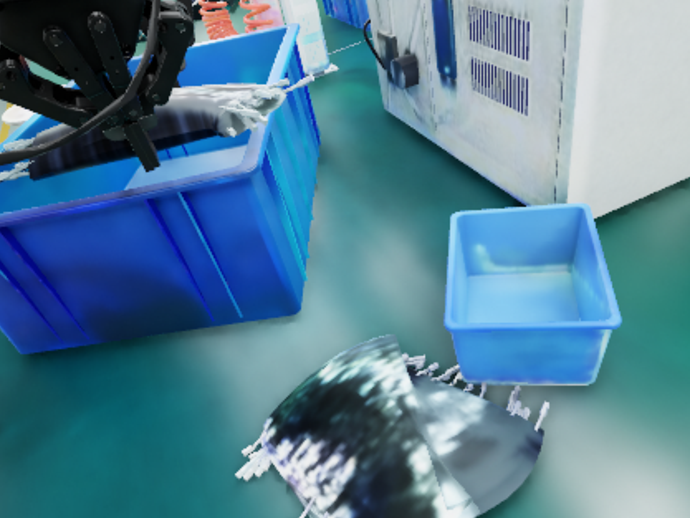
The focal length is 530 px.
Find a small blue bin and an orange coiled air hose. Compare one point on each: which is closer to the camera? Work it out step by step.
Small blue bin: pixel (527, 260), depth ≈ 49.7 cm
Orange coiled air hose: pixel (224, 22), depth ≈ 117.4 cm
Depths: 49.7 < 117.4
Closer to the camera: small blue bin
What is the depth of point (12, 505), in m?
0.44
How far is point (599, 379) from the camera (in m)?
0.41
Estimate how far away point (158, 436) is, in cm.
46.0
